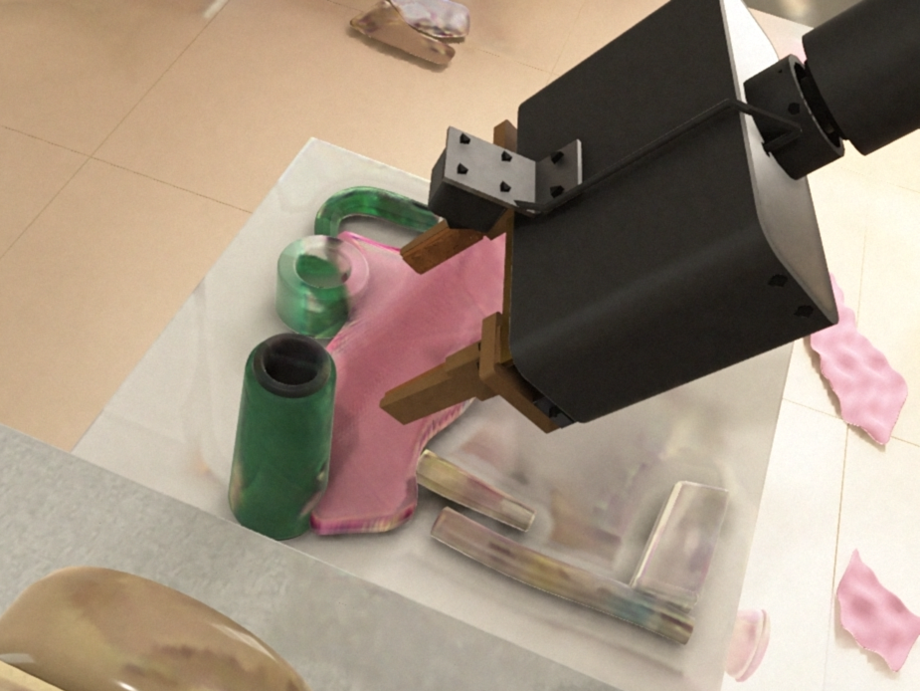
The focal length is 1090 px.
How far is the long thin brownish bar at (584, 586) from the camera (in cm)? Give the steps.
True size ≈ 13.0 cm
Endpoints: (434, 522), (692, 633)
Size in pixels = sqrt((692 - 434)^2 + (633 - 522)^2) = 281 px
Depth = focal length * true size / size in pixels = 1090 * 13.0 / 281 = 50.4 cm
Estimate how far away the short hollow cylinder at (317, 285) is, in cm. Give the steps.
True size ≈ 4.7 cm
Endpoints: (276, 275), (360, 296)
Size in pixels = sqrt((360 - 276)^2 + (296 - 275)^2) = 87 px
Depth = focal length * true size / size in pixels = 1090 * 4.7 / 87 = 58.9 cm
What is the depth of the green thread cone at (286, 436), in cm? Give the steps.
True size ≈ 4.1 cm
Endpoints: (236, 430), (331, 442)
Size in pixels = sqrt((331 - 236)^2 + (442 - 430)^2) = 96 px
Depth = focal length * true size / size in pixels = 1090 * 4.1 / 96 = 46.6 cm
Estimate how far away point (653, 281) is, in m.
0.312
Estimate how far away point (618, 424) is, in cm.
59.4
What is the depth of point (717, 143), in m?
0.323
